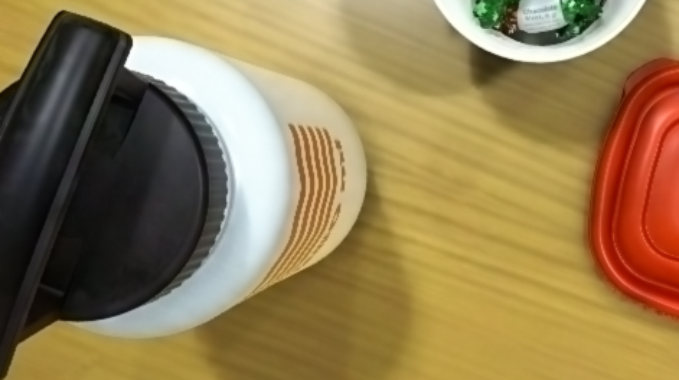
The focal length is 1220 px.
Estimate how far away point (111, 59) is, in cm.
28.7
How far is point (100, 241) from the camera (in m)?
0.317
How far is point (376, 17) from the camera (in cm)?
56.1
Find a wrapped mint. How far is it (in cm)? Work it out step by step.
Position in the image: (539, 7)
Opposite edges: (503, 19), (598, 3)
Span in the image = √((598 − 503)² + (19 − 3)²) = 96 px
True span ≈ 4.0 cm
Depth = focal length × true span ÷ span in the image = 1220 × 4.0 ÷ 96 = 50.8 cm
